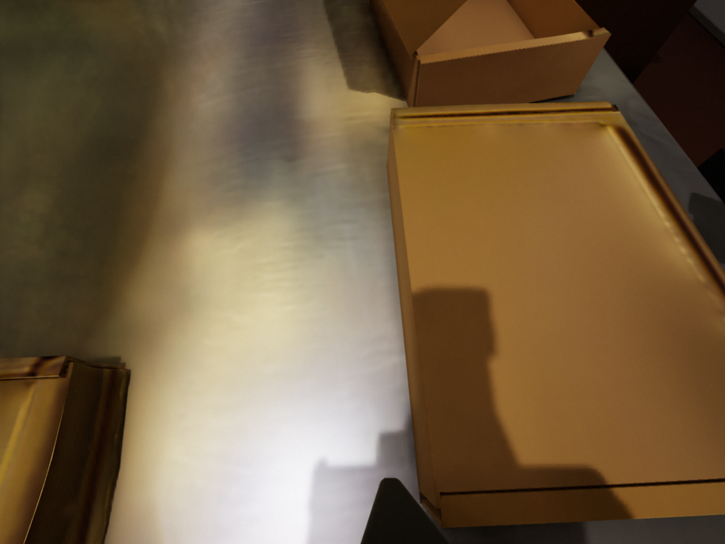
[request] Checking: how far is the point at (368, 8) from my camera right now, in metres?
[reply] 0.302 metres
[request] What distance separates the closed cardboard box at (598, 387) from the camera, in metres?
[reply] 0.113 metres
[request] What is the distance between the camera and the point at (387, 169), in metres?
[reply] 0.211 metres
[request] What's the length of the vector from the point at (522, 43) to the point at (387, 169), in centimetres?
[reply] 11.4 centimetres
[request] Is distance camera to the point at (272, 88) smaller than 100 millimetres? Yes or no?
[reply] no
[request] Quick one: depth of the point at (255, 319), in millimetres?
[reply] 169 millimetres
